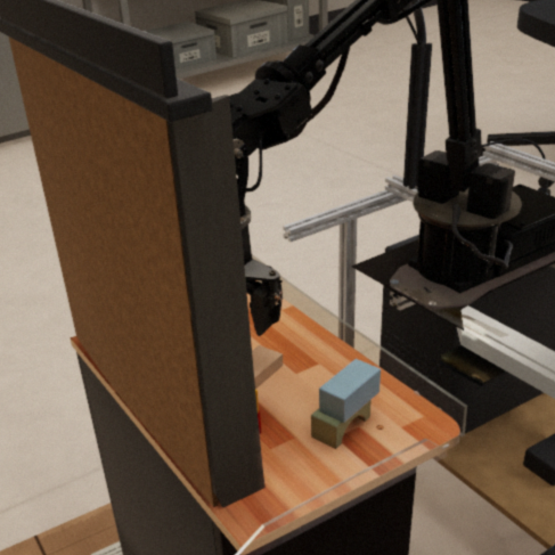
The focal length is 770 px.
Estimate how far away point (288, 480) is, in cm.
71.2
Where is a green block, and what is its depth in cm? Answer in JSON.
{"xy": [331, 438], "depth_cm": 73.6}
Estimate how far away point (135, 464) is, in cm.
89.3
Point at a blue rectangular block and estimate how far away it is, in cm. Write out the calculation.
Location: (335, 393)
Edges: (322, 413), (376, 366)
Apparent size = √((376 − 322)² + (413 − 366)²) = 72 px
Physical size ≈ 6.9 cm
Distance from the camera = focal length × physical size / apparent size = 770 × 6.9 / 72 = 73.8 cm
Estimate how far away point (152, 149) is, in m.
0.527
